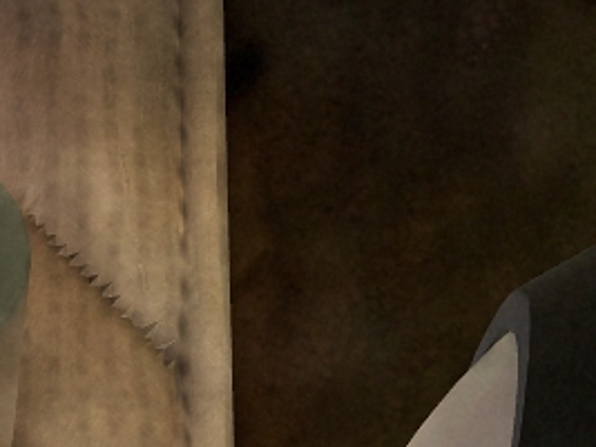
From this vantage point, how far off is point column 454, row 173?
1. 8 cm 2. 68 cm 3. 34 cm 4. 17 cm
2.
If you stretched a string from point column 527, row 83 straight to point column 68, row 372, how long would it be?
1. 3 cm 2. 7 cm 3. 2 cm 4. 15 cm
2.
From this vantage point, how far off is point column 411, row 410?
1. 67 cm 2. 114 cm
1.
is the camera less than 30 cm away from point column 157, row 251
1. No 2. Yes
1.
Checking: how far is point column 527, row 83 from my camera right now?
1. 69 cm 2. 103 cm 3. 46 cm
1.
